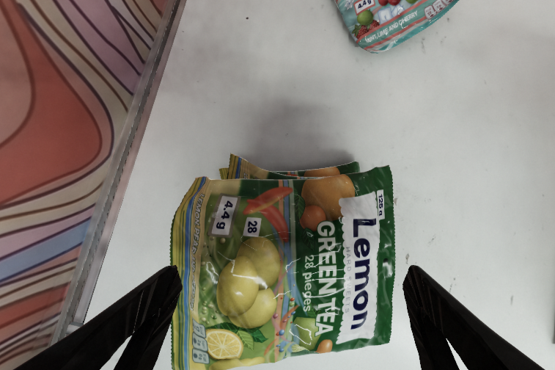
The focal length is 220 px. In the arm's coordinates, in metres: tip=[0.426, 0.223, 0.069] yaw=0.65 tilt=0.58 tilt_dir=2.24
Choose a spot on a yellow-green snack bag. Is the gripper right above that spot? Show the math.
Yellow-green snack bag: pixel (315, 241)
Where the gripper would land: (294, 252)
Error right in the picture: about 0.013 m
Error up in the picture: about 0.005 m
Picture right, in the arm's axes = (cos(yaw), sin(yaw)) = (cos(0.65), sin(0.65)) = (0.796, 0.605)
Picture up, in the arm's axes = (-sin(yaw), cos(yaw)) = (-0.605, 0.796)
Move = error right * picture right + error up * picture up = 0.013 * (0.796, 0.605) + 0.005 * (-0.605, 0.796) = (0.007, 0.012) m
Target = tip + move = (0.426, 0.223) + (0.007, 0.012) = (0.433, 0.235) m
Distance to move = sqrt(0.007^2 + 0.012^2) = 0.014 m
Lined up (within 0.02 m)? 0.014 < 0.02, so yes
